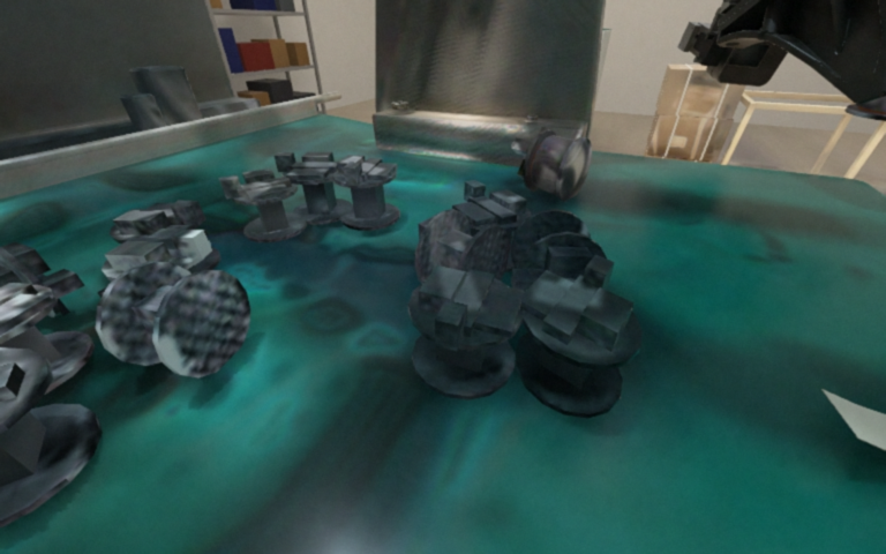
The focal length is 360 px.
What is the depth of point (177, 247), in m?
0.112
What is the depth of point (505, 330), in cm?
8.1
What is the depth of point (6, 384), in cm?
6.8
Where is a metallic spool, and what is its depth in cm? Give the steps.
Position in the image: (547, 167)
Opposite edges: (523, 156), (588, 172)
Apparent size = sqrt((588 - 523)^2 + (172 - 156)^2) = 67 px
Actual size: about 3.7 cm
Distance = focal length * actual size / apparent size = 360 * 3.7 / 67 = 19.9 cm
